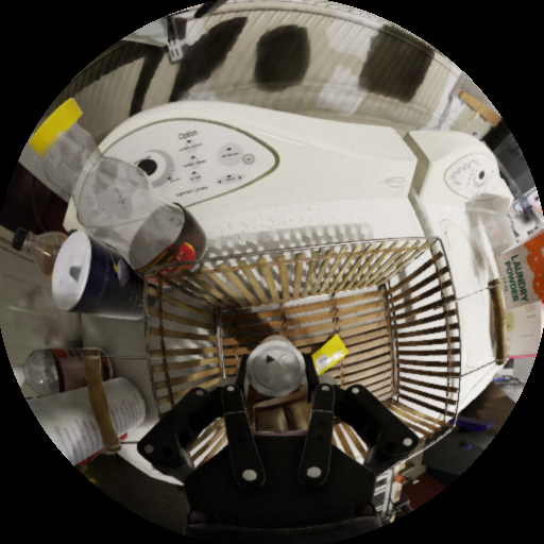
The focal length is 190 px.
Prompt: Now determine: the slatted basket at (102, 400) or the yellow packet at (329, 352), which is farther from the camera? Reply in plain English.
Response: Probably the yellow packet.

Prompt: Any idea how far the slatted basket at (102, 400) is from the white laundry machine at (468, 271)? Roughly is fine. Reply in plain English.
Response: Looks like 59 cm.

Prompt: Report the depth value at the point at (303, 210). Roughly is fine. Reply in plain English.
Response: That's 28 cm.

Prompt: please estimate depth for the small container at (266, 370)
Roughly is fine. Reply in plain English.
Response: Its depth is about 12 cm.

